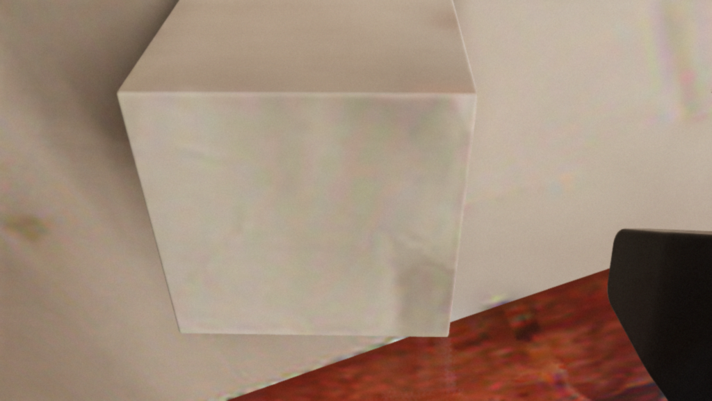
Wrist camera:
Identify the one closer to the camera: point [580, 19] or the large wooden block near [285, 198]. large wooden block near [285, 198]
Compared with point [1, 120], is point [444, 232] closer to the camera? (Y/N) Y
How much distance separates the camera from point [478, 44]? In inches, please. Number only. 6.3
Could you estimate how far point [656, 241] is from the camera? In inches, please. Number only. 2.9
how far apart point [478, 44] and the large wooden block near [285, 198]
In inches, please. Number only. 2.9
